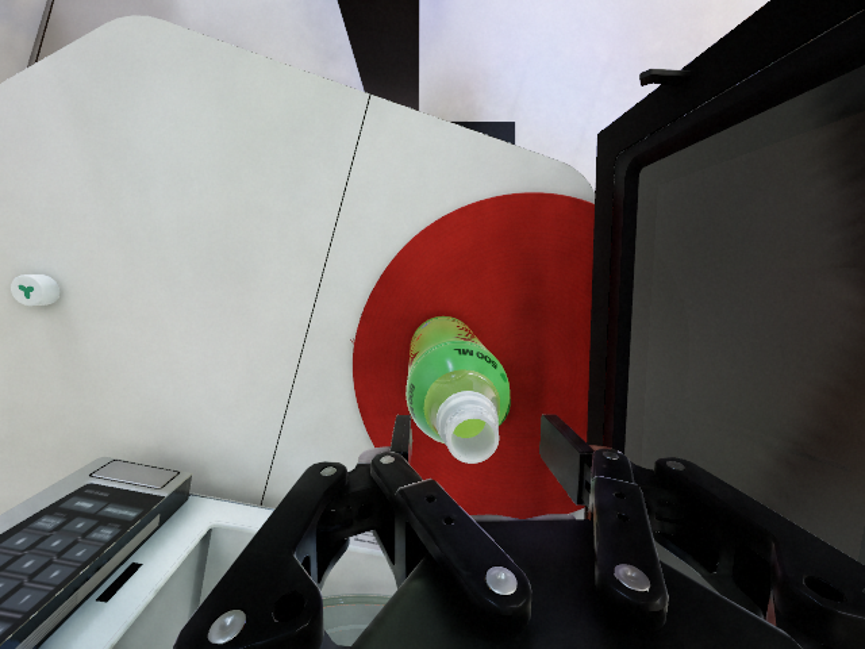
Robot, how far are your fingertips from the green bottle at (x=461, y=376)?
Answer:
3.3 cm in a straight line.
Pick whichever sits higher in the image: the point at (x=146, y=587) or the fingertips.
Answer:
In the image, the fingertips appear higher than the point at (x=146, y=587).
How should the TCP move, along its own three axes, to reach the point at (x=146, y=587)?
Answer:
The fingertips will meet the point at (x=146, y=587) after a gripper-frame move of 23.5 cm to the left, 16.0 cm down and 7.6 cm forward.
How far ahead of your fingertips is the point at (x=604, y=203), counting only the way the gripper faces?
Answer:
The point at (x=604, y=203) is 15.2 cm ahead.
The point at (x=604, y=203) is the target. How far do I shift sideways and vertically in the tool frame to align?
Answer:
To center the point at (x=604, y=203) on the tool axis, the gripper moves 14.1 cm to the right and 13.9 cm up.
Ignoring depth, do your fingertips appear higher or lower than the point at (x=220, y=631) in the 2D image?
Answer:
In the 2D image, the fingertips appear higher than the point at (x=220, y=631).
